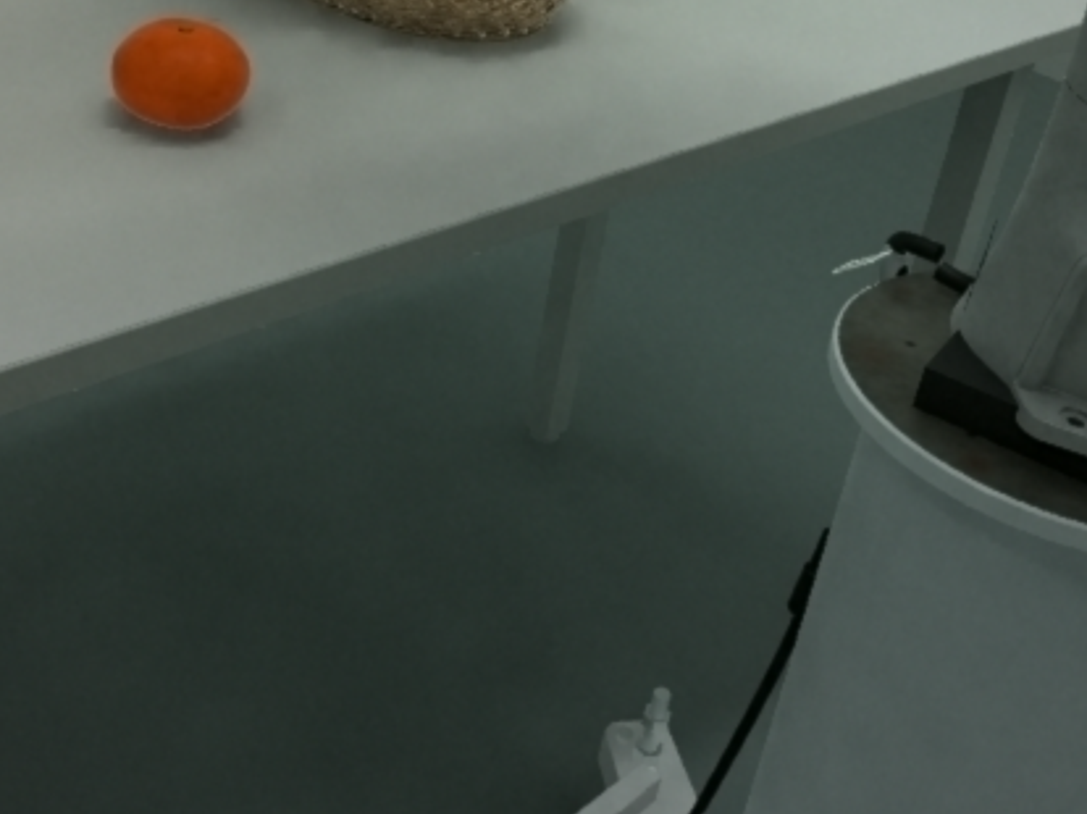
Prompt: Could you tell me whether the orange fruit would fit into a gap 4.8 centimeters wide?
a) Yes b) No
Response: b

